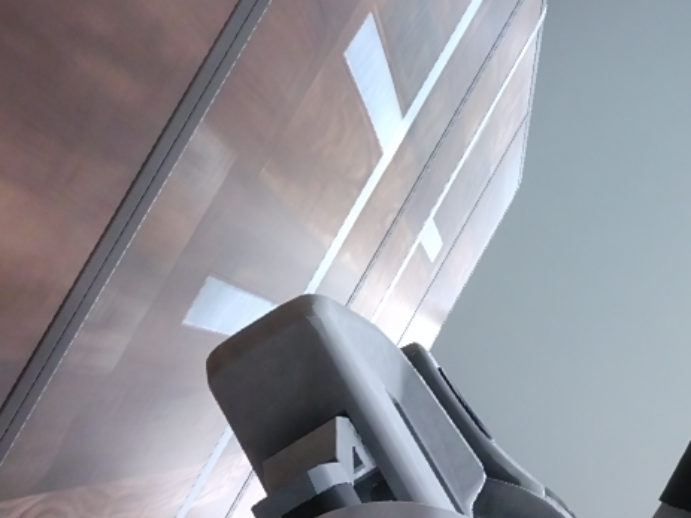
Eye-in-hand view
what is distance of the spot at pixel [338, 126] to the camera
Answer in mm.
roughly 507 millimeters
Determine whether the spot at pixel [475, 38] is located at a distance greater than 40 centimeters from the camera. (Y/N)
Y
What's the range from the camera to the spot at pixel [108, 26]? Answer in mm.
roughly 266 millimeters
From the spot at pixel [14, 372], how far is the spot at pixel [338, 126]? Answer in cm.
roughly 24.2 centimeters
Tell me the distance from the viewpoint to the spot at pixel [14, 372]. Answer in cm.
roughly 31.8 centimeters
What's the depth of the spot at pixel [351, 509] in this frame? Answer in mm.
roughly 129 millimeters
